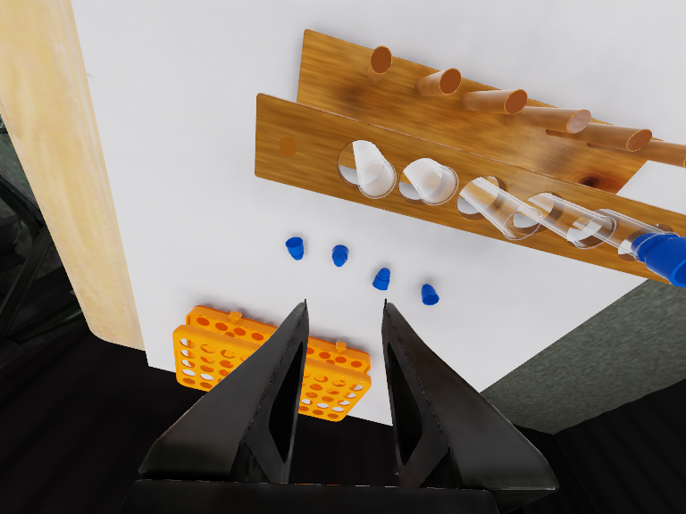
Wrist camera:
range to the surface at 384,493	4.2 cm
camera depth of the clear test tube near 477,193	11.2 cm
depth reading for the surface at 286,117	9.8 cm
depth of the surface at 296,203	20.7 cm
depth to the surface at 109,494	78.6 cm
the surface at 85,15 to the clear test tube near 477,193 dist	25.8 cm
